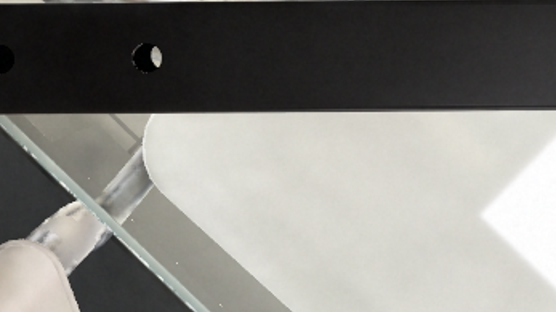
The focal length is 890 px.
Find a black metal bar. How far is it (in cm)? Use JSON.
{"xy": [21, 53], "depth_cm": 19.8}
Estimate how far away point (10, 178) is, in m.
0.695
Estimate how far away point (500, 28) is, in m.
0.196
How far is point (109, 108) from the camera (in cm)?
19.8
